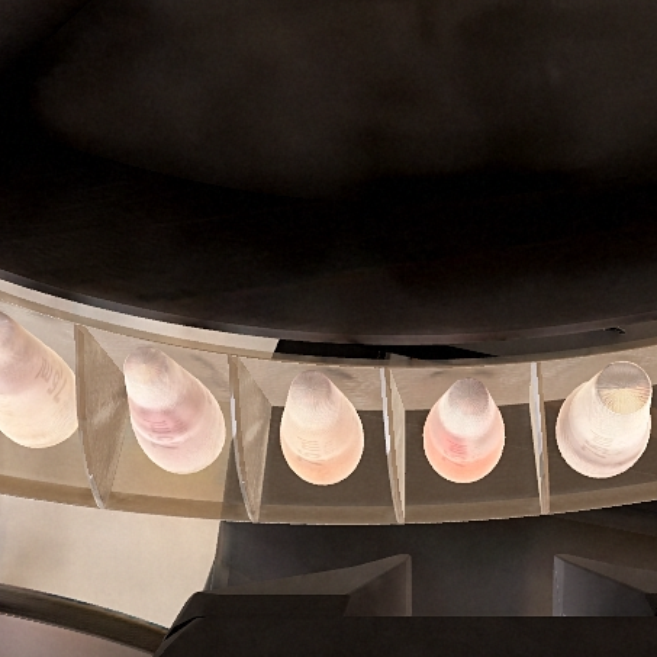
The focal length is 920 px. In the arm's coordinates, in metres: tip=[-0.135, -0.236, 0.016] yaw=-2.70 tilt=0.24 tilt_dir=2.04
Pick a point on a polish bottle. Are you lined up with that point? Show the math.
Polish bottle: pixel (620, 435)
Where the gripper would land: (476, 455)
Offset right in the image ≈ 0.031 m
Offset up in the image ≈ 0.013 m
Image right, in the arm's axes = (cos(yaw), sin(yaw)) = (cos(-2.70), sin(-2.70)) = (-0.904, -0.427)
Image up, in the arm's axes = (-sin(yaw), cos(yaw)) = (0.427, -0.904)
Move = offset right × image right + offset up × image up = 0.031 × (-0.904, -0.427) + 0.013 × (0.427, -0.904) = (-0.022, -0.025) m
New position = tip + move = (-0.135, -0.236) + (-0.022, -0.025) = (-0.157, -0.261) m
Length of the move = √((-0.022)² + (-0.025)²) = 0.033 m
Lined up (within 0.02 m)? 0.033 ≥ 0.02, so no
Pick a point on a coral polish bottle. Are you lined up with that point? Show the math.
Coral polish bottle: pixel (473, 431)
Where the gripper would land: (476, 455)
Offset right in the image ≈ -0.001 m
Offset up in the image ≈ 0.017 m
Image right, in the arm's axes = (cos(yaw), sin(yaw)) = (cos(-2.70), sin(-2.70)) = (-0.904, -0.427)
Image up, in the arm's axes = (-sin(yaw), cos(yaw)) = (0.427, -0.904)
Move = offset right × image right + offset up × image up = -0.001 × (-0.904, -0.427) + 0.017 × (0.427, -0.904) = (0.008, -0.015) m
New position = tip + move = (-0.135, -0.236) + (0.008, -0.015) = (-0.127, -0.251) m
Length of the move = √(0.008² + (-0.015)²) = 0.017 m
Lined up (within 0.02 m)? 0.017 < 0.02, so yes
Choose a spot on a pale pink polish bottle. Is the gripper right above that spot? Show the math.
Pale pink polish bottle: pixel (187, 441)
Where the gripper would land: (476, 455)
Offset right in the image ≈ -0.071 m
Offset up in the image ≈ 0.000 m
Image right, in the arm's axes = (cos(yaw), sin(yaw)) = (cos(-2.70), sin(-2.70)) = (-0.904, -0.427)
Image up, in the arm's axes = (-sin(yaw), cos(yaw)) = (0.427, -0.904)
Move = offset right × image right + offset up × image up = -0.071 × (-0.904, -0.427) + 0.000 × (0.427, -0.904) = (0.064, 0.030) m
New position = tip + move = (-0.135, -0.236) + (0.064, 0.030) = (-0.071, -0.206) m
Length of the move = √(0.064² + 0.030²) = 0.071 m
Lined up (within 0.02 m)? 0.071 ≥ 0.02, so no
